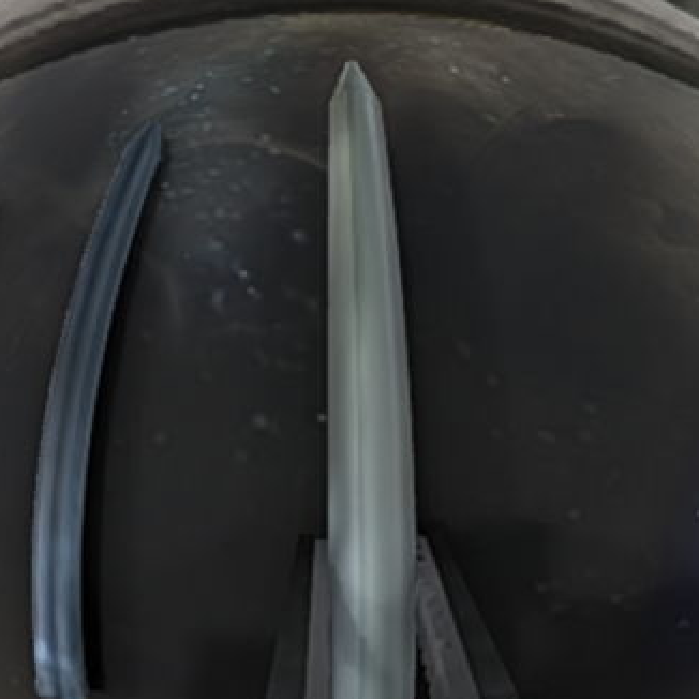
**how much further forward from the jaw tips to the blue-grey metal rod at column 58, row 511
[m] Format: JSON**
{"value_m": 0.005}

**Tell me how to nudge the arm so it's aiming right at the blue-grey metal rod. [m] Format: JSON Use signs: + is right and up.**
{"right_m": -0.082, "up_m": 0.002}

